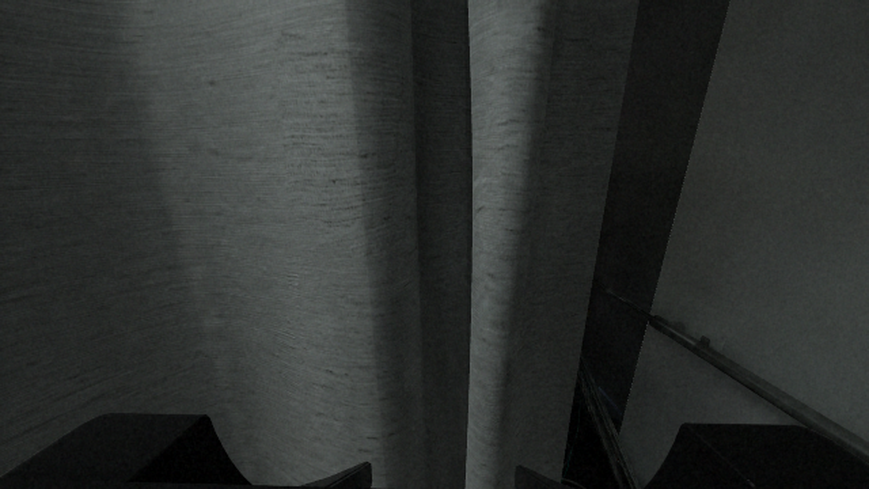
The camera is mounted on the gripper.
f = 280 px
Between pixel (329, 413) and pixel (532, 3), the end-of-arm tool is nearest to pixel (329, 413).
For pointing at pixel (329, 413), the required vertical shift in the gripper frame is down.
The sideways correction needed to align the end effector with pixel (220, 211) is 16 centimeters to the left.
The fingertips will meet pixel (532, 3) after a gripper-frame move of 4 centimeters to the right, 21 centimeters up and 5 centimeters forward.
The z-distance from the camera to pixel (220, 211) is 20 centimeters.
